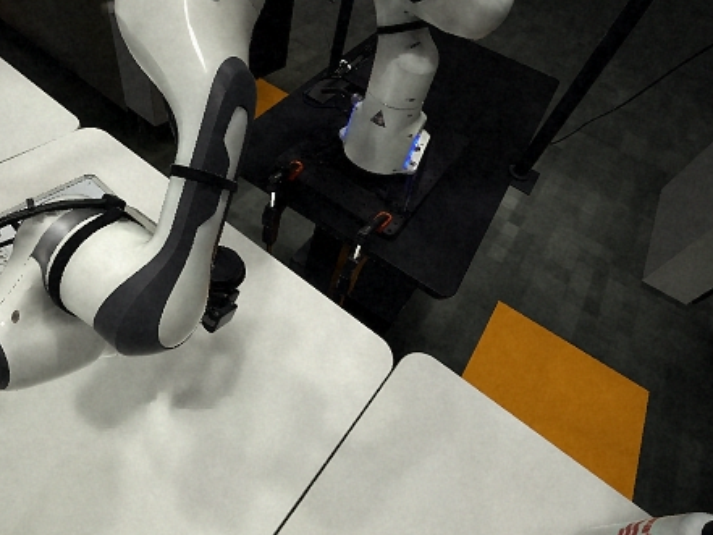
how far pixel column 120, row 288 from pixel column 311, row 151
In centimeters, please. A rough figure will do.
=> 69 cm
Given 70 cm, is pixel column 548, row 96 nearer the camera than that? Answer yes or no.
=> no
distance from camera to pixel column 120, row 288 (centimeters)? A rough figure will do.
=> 31 cm
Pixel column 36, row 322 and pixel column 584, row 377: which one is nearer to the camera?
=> pixel column 36, row 322
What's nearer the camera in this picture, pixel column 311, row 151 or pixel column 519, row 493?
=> pixel column 519, row 493
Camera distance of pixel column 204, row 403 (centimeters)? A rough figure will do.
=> 67 cm
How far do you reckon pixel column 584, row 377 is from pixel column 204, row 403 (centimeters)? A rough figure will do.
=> 162 cm
